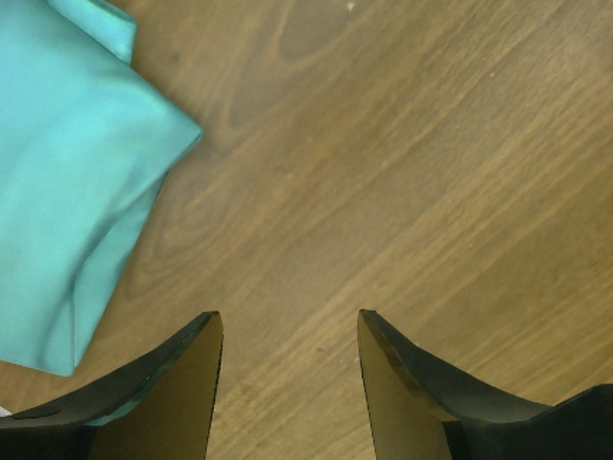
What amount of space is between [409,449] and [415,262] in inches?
5.85

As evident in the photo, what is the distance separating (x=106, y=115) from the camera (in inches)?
7.81

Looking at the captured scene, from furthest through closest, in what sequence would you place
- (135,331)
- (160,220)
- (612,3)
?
(135,331)
(160,220)
(612,3)

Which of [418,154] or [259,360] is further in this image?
[259,360]

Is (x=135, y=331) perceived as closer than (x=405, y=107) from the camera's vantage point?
No

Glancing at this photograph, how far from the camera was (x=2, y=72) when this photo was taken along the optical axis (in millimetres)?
192

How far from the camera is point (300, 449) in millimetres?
280

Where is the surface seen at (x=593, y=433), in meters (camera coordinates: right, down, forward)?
(0.021, 0.015, 0.036)

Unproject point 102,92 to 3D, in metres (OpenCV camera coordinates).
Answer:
(-0.083, -0.056, 0.195)

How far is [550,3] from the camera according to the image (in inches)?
7.19

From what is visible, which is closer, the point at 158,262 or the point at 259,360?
the point at 158,262

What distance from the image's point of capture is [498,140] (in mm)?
204

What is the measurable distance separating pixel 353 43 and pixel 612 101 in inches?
4.19

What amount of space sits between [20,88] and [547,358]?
274mm

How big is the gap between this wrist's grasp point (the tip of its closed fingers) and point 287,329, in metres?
0.108

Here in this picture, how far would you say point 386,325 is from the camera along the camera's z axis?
0.127 m

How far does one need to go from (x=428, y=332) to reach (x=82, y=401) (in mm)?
194

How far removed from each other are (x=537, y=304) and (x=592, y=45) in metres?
0.117

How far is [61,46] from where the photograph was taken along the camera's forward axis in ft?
0.618

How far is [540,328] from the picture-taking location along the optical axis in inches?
9.46

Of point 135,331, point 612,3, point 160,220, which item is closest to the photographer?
point 612,3

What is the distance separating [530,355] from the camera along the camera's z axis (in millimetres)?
247

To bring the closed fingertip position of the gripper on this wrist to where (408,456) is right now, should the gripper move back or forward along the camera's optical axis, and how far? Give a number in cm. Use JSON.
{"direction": "back", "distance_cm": 5.6}

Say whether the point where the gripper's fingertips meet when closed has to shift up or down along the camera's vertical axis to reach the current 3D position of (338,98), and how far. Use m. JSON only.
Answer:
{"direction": "up", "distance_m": 0.076}

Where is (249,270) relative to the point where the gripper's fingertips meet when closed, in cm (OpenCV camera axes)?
(-2.3, -0.2, 9.1)

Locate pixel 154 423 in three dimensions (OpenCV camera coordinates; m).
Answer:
(-0.028, 0.035, 0.087)

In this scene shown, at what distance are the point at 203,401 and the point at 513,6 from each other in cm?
17.6
